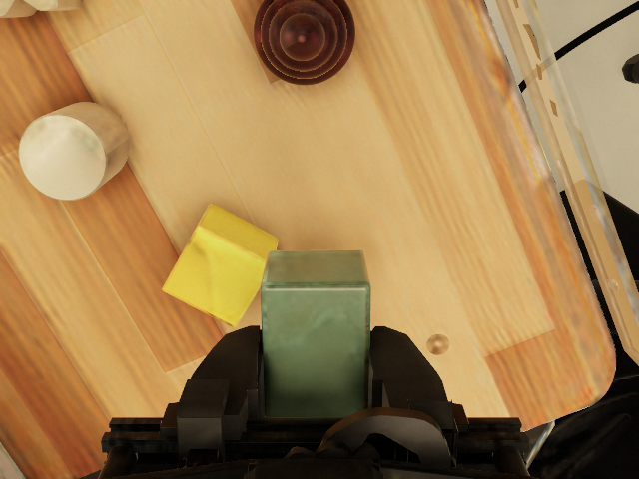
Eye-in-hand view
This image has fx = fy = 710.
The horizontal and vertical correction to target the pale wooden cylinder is 7.3 centimetres left and 5.3 centimetres up.
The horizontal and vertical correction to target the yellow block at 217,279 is 3.4 centimetres left and 1.0 centimetres up.
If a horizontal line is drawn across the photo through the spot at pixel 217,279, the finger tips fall below it.
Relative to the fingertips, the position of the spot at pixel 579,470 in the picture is lower.
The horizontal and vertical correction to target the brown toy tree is 0.2 centimetres left and 8.8 centimetres up.
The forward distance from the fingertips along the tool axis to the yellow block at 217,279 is 3.9 centimetres.
